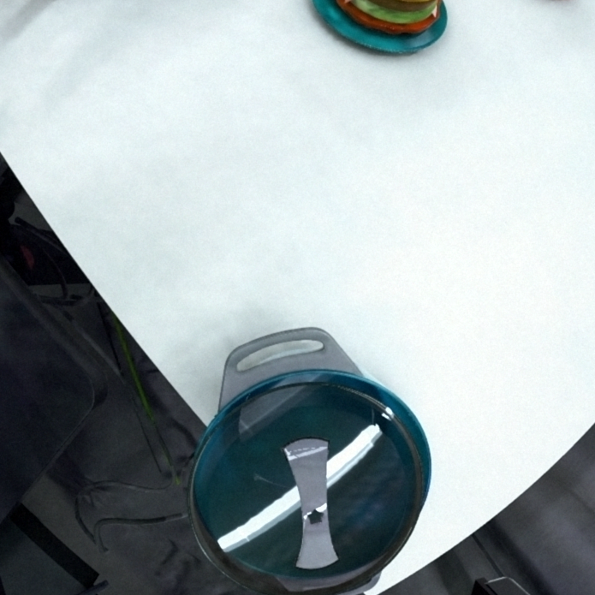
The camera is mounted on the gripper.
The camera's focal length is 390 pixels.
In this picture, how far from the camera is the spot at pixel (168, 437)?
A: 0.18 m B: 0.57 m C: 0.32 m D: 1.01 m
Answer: D
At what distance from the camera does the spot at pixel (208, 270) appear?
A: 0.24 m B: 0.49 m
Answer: A
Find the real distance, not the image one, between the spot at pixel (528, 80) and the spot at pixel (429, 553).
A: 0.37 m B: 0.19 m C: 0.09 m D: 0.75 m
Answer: A
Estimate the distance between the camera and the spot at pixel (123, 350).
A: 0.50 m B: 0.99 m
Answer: B
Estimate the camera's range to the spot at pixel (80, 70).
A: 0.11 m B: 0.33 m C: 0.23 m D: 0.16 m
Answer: C
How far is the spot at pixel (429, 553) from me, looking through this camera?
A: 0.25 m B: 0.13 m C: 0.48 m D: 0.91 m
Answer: A
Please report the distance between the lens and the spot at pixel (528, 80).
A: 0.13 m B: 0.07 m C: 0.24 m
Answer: C
